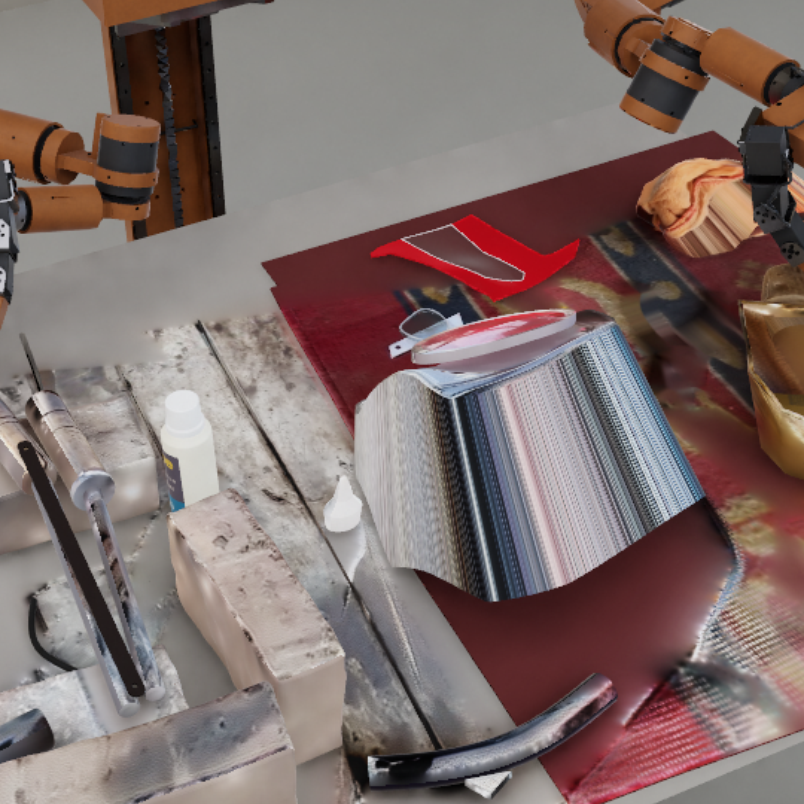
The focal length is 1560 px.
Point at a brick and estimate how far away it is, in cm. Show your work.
Pixel: (212, 563)
Edges: (185, 508), (342, 745)
Size in pixels = √((342 − 185)² + (745 − 508)²) = 284 px
Real size ≈ 23.5 cm
Depth = focal length × real size ÷ size in pixels = 1560 × 23.5 ÷ 284 = 129.1 cm
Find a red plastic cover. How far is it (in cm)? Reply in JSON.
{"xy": [512, 274], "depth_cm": 176.3}
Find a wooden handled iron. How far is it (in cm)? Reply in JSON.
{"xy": [63, 438], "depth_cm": 142.6}
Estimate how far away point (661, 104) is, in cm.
158.8
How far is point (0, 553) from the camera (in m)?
1.455
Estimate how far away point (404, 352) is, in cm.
166.3
